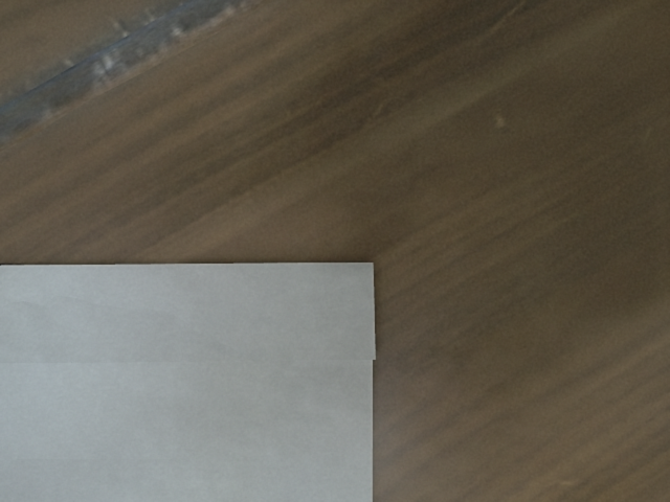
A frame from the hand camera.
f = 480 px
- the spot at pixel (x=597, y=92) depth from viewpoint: 7.4 inches
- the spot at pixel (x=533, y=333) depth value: 7.2 inches
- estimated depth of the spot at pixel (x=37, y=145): 7.4 inches
